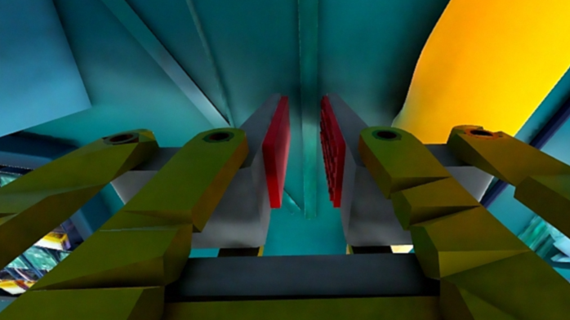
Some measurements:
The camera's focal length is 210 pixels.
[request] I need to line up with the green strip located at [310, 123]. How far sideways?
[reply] right by 0.003m
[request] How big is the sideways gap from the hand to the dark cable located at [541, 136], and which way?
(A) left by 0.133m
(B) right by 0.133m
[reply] B
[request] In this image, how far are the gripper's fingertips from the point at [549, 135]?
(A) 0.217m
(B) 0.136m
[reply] B
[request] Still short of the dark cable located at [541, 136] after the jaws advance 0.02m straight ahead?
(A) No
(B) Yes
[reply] A
